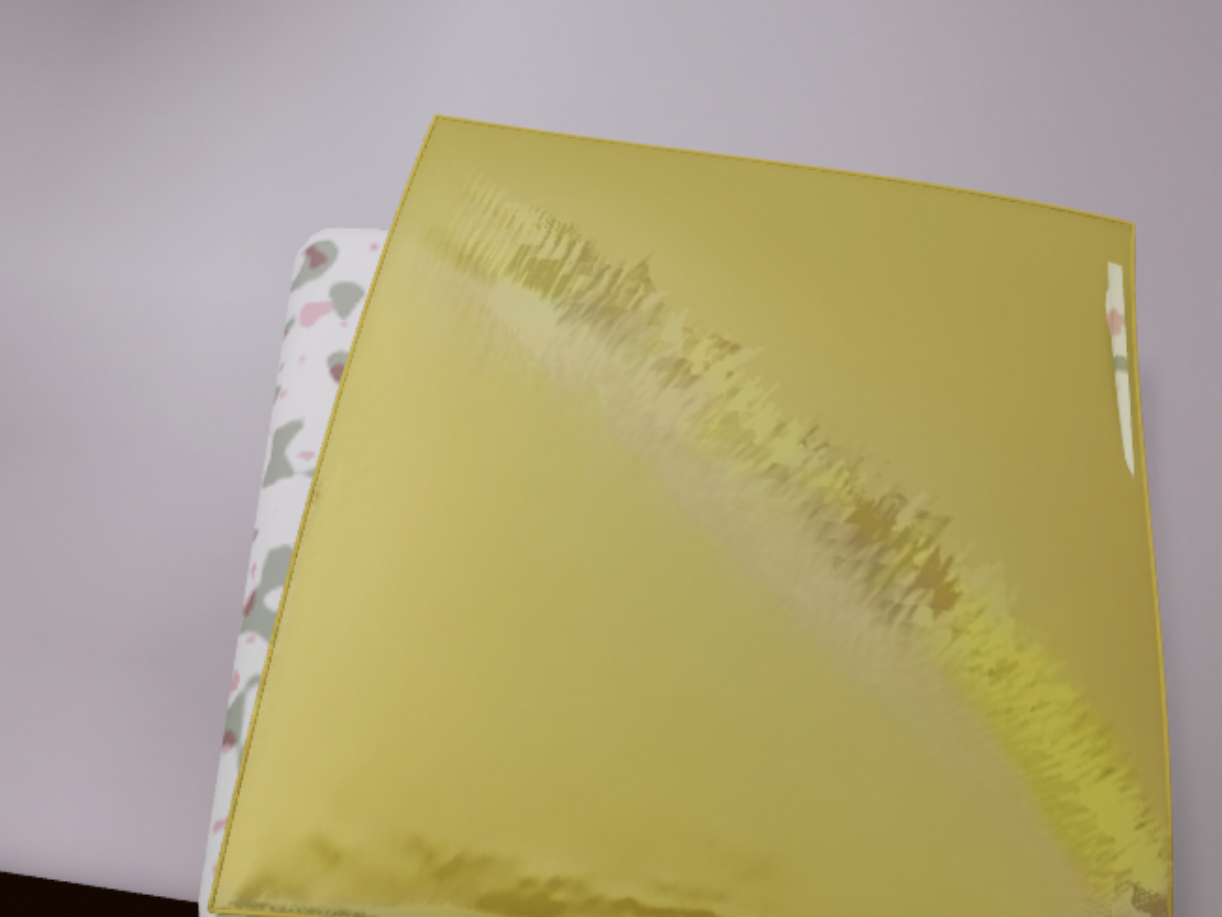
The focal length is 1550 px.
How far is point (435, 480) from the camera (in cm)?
105.8
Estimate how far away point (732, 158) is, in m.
1.21
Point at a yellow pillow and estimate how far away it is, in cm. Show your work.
Pixel: (710, 667)
Edges: (301, 519), (1161, 628)
Span in the image = sqrt((1161 - 301)**2 + (628 - 519)**2) = 867 px
True span ~ 57.8 cm
Distance from the camera = focal length * true span / span in the image = 1550 * 57.8 / 867 = 103.3 cm
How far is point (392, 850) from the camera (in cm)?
98.0
